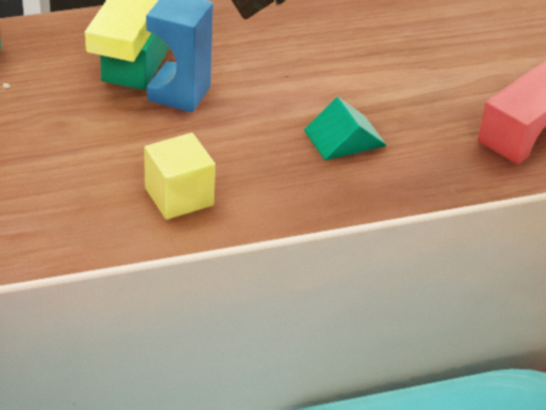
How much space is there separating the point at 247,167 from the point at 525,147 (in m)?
0.157

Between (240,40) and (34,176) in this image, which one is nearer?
(34,176)

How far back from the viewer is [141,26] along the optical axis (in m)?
0.716

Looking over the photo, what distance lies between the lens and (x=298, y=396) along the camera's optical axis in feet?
1.736

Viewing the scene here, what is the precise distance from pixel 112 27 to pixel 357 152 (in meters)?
0.157

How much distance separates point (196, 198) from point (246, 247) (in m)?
0.242

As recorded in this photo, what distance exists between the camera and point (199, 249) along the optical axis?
0.647 metres

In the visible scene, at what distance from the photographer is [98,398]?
47.8 centimetres

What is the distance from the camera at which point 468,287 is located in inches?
19.32

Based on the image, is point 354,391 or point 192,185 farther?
point 192,185

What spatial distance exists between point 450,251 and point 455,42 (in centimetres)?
36.5

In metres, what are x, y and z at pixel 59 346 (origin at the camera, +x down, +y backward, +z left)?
(0.049, -0.437, 0.075)

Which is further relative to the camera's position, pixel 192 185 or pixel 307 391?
pixel 192 185

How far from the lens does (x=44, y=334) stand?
42.7 cm

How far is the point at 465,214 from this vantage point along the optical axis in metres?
0.442

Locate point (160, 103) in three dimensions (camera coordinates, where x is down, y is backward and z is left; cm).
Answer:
(-6.0, -73.4, 6.6)

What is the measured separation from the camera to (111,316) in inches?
16.93
